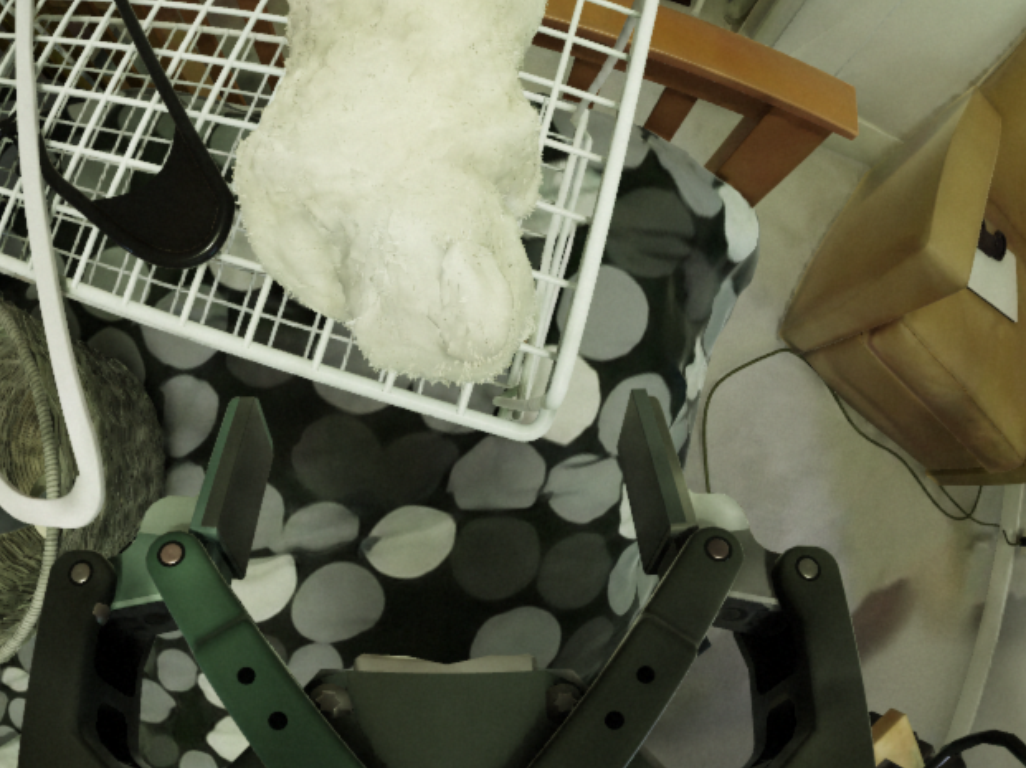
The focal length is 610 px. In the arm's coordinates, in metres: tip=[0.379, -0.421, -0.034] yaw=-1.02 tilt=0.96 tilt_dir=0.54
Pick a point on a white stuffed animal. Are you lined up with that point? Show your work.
White stuffed animal: pixel (423, 149)
Spot straight below the gripper: (440, 411)
Offset right in the picture ≈ -0.006 m
Offset up in the picture ≈ 0.057 m
Picture right, in the arm's axes = (cos(yaw), sin(yaw)) = (cos(-1.02), sin(-1.02)) = (0.523, -0.852)
Picture up, in the arm's axes = (-sin(yaw), cos(yaw)) = (0.852, 0.523)
Move = offset right × picture right + offset up × picture up = -0.006 × (0.523, -0.852) + 0.057 × (0.852, 0.523) = (0.045, 0.035) m
Goal = tip + move = (0.379, -0.421) + (0.045, 0.035) = (0.424, -0.386) m
Length of the move = √(0.045² + 0.035²) = 0.057 m
Lined up (within 0.02 m)? 0.057 ≥ 0.02, so no
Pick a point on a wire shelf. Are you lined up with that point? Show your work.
Wire shelf: pixel (342, 380)
Spot straight below the gripper: (440, 411)
Offset right in the picture ≈ -0.035 m
Offset up in the picture ≈ 0.011 m
Picture right, in the arm's axes = (cos(yaw), sin(yaw)) = (cos(-1.02), sin(-1.02)) = (0.523, -0.852)
Picture up, in the arm's axes = (-sin(yaw), cos(yaw)) = (0.852, 0.523)
Move = offset right × picture right + offset up × picture up = -0.035 × (0.523, -0.852) + 0.011 × (0.852, 0.523) = (-0.009, 0.036) m
Goal = tip + move = (0.379, -0.421) + (-0.009, 0.036) = (0.370, -0.385) m
Length of the move = √((-0.009)² + 0.036²) = 0.037 m
Lined up (within 0.02 m)? 0.037 ≥ 0.02, so no
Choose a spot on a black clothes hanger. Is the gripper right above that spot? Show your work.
Black clothes hanger: pixel (149, 225)
Spot straight below the gripper: (440, 411)
Offset right in the picture ≈ -0.111 m
Offset up in the picture ≈ 0.066 m
Picture right, in the arm's axes = (cos(yaw), sin(yaw)) = (cos(-1.02), sin(-1.02)) = (0.523, -0.852)
Picture up, in the arm's axes = (-sin(yaw), cos(yaw)) = (0.852, 0.523)
Move = offset right × picture right + offset up × picture up = -0.111 × (0.523, -0.852) + 0.066 × (0.852, 0.523) = (-0.002, 0.129) m
Goal = tip + move = (0.379, -0.421) + (-0.002, 0.129) = (0.377, -0.292) m
Length of the move = √((-0.002)² + 0.129²) = 0.129 m
Lined up (within 0.02 m)? 0.129 ≥ 0.02, so no
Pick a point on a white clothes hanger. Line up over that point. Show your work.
White clothes hanger: pixel (45, 268)
Spot straight below the gripper: (440, 411)
Offset right in the picture ≈ -0.157 m
Offset up in the picture ≈ 0.048 m
Picture right, in the arm's axes = (cos(yaw), sin(yaw)) = (cos(-1.02), sin(-1.02)) = (0.523, -0.852)
Picture up, in the arm's axes = (-sin(yaw), cos(yaw)) = (0.852, 0.523)
Move = offset right × picture right + offset up × picture up = -0.157 × (0.523, -0.852) + 0.048 × (0.852, 0.523) = (-0.041, 0.159) m
Goal = tip + move = (0.379, -0.421) + (-0.041, 0.159) = (0.338, -0.262) m
Length of the move = √((-0.041)² + 0.159²) = 0.164 m
Already lined up (within 0.02 m)? 0.164 ≥ 0.02, so no
